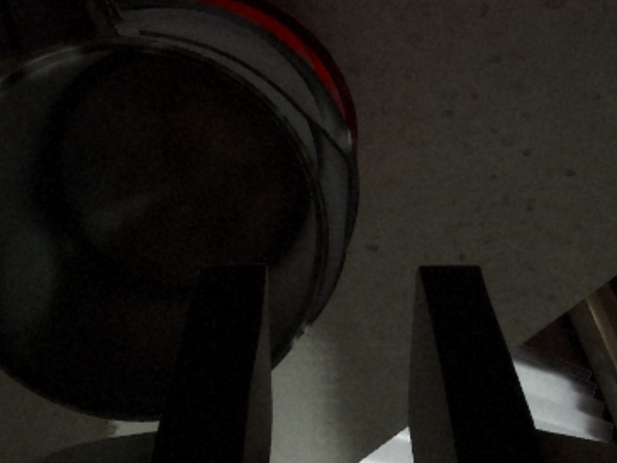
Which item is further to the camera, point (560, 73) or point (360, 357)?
point (360, 357)

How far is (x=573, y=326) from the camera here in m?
1.586

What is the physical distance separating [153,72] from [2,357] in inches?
1.95

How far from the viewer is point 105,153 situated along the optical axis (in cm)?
15.4

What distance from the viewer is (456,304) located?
0.299 ft

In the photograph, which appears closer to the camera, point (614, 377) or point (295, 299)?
point (295, 299)

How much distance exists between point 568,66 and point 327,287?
9.5 cm

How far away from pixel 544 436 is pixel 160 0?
8.1 cm

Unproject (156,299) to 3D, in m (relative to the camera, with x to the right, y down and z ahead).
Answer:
(-0.026, 0.012, 0.160)

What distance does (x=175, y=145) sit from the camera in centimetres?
15.2

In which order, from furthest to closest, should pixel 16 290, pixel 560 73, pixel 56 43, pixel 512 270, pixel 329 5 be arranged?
1. pixel 512 270
2. pixel 560 73
3. pixel 329 5
4. pixel 16 290
5. pixel 56 43

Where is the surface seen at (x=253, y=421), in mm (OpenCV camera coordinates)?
(-5, 17, 84)

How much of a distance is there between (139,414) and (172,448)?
0.062 metres

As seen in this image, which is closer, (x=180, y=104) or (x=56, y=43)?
(x=56, y=43)

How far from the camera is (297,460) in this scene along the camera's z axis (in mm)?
320

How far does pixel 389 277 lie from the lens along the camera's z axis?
0.251 meters

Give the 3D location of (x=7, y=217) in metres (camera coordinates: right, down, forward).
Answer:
(-0.046, -0.002, 0.145)

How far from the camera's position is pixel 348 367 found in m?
0.281

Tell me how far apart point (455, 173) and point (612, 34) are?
0.158ft

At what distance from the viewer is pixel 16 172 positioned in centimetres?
14.6

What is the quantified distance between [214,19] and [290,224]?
0.035 metres

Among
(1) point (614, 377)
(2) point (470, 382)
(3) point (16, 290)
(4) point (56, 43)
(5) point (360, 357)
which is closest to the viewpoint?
(2) point (470, 382)

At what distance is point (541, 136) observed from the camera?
22.0 centimetres
